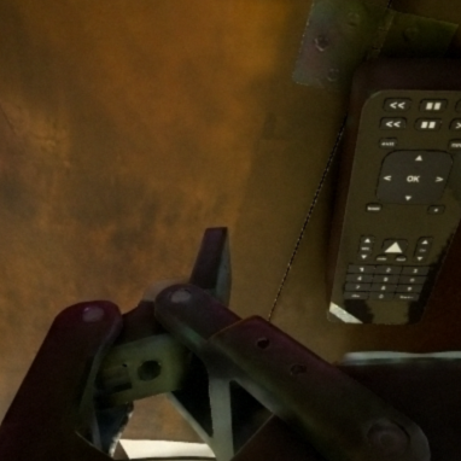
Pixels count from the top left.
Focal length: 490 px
Compute the left/right, up/down and forward/back components of the move to the black remote control seen at 394,267, in the hand frame. No need to be exact.
Answer:
right 1in, down 2in, forward 3in
In this image, is pixel 313,261 less than 2in from the tips of the fingers?
Answer:
no
What distance lies between pixel 445,111 and the tips of the gripper? No need to be exact.
Answer:
3in
Advance the TCP 5.9in along its approach direction: would it remain short of pixel 197,199?
Answer:
no
